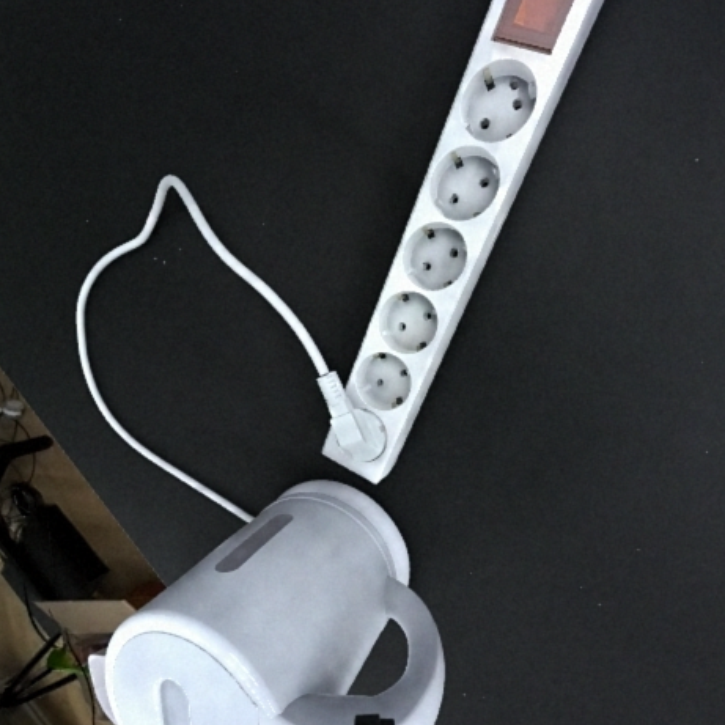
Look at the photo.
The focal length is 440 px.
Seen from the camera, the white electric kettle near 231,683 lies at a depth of 192 millimetres.
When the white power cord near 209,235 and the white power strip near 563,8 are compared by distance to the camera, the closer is the white power strip.
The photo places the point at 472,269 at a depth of 270 millimetres.
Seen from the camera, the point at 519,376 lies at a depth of 302 millimetres.
